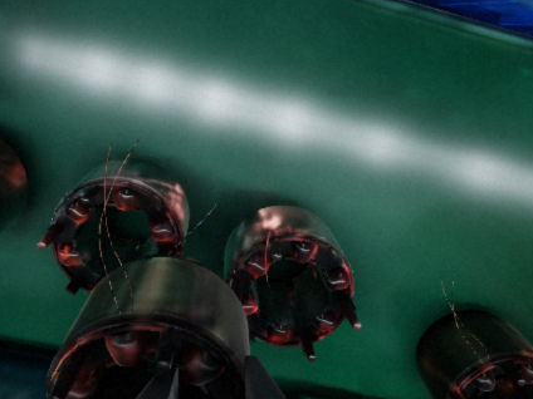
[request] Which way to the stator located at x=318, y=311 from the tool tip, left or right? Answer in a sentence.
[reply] To center on the stator located at x=318, y=311, the arm must translate right.
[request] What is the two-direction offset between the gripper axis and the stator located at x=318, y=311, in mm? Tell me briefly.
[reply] The gripper should go 39 millimeters right and 17 millimeters down.
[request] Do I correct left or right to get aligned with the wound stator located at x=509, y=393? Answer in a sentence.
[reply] In this image, the wound stator located at x=509, y=393 sits on the gripper's right.
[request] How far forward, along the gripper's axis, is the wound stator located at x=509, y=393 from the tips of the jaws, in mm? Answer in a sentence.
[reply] To be level with the wound stator located at x=509, y=393, the gripper must still advance 68 millimeters.
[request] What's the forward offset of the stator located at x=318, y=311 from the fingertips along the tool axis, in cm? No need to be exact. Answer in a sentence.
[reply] For the fingertips to be even with the stator located at x=318, y=311, the arm must advance 5 centimeters.
